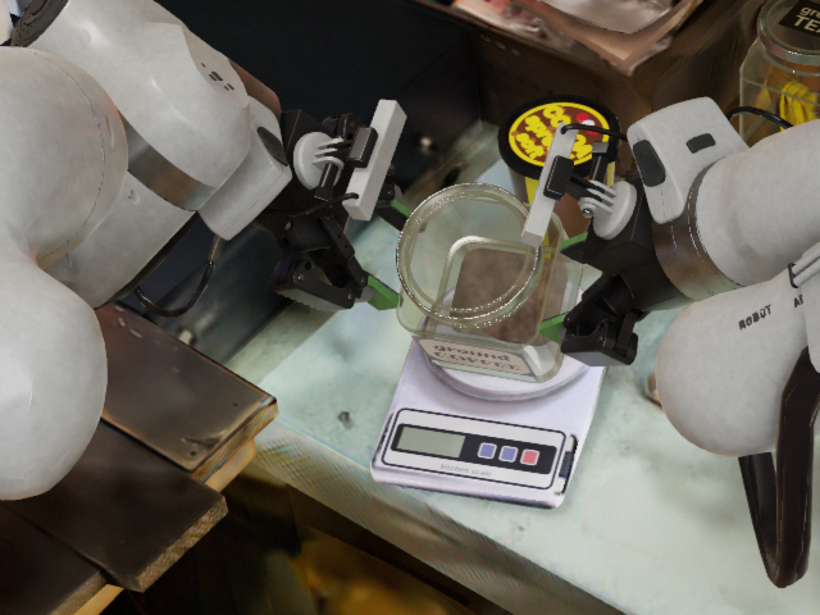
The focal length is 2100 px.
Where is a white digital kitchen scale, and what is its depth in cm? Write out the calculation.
Location: (432, 410)
Edges: (389, 406), (585, 437)
Apparent span = √((585 − 389)² + (437 − 406)²) = 198 px
True span ≈ 15.1 cm
Distance from the camera = focal length × true span ÷ apparent span = 2100 × 15.1 ÷ 198 = 160.2 cm
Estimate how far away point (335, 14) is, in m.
1.796
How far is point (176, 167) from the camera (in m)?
1.266
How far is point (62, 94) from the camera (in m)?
1.015
